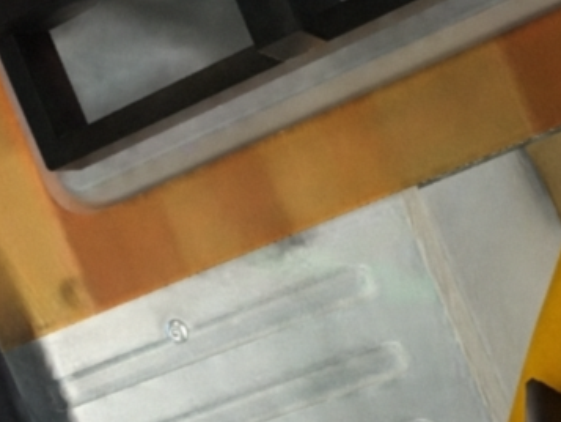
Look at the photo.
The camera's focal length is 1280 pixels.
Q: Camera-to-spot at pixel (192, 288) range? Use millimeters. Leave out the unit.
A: 300
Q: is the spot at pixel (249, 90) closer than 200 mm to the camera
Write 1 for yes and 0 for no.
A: 0
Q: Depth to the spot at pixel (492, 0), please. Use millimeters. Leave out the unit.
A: 237
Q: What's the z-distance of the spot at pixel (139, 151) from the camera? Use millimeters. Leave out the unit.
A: 280
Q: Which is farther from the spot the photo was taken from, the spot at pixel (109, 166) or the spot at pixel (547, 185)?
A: spot at pixel (547, 185)
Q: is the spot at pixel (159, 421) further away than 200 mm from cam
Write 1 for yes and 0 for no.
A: 1
